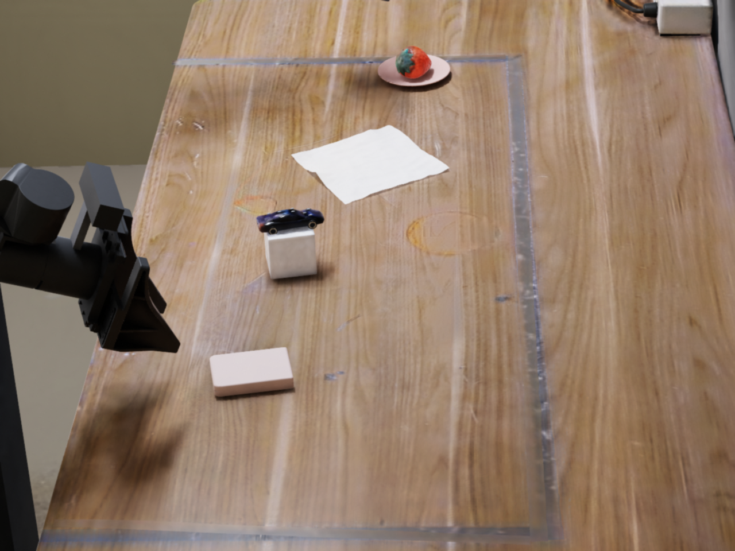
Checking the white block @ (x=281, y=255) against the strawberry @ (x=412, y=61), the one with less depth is the white block.
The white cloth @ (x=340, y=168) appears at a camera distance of 8.7 feet.
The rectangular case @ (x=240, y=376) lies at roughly 7.3 feet from the camera.
